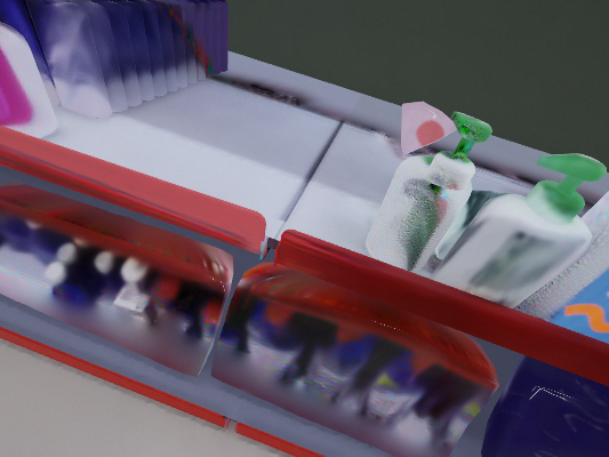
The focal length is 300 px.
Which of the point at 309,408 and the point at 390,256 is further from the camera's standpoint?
the point at 309,408

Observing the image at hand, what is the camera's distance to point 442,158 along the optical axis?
21.9 cm

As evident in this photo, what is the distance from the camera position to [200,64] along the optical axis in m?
0.563

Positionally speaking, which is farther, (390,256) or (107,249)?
(107,249)

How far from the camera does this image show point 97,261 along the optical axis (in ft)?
1.584

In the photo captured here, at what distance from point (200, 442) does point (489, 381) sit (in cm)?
45.8

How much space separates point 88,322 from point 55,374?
5.66 inches

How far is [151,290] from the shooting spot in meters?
0.467

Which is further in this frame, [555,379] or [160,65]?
[160,65]

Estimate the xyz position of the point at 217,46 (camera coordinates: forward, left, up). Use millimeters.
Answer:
(590, 164, 349)

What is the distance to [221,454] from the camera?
50.1 centimetres

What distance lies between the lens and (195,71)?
0.558 metres

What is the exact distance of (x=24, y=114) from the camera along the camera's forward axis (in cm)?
33.4

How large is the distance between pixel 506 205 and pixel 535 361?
26.9cm

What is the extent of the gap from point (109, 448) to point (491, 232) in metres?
0.618

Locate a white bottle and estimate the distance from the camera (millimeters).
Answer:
(531, 256), 212 millimeters

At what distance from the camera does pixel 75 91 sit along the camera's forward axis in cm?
39.7

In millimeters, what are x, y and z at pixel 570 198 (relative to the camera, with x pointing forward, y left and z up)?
(191, -180, 20)
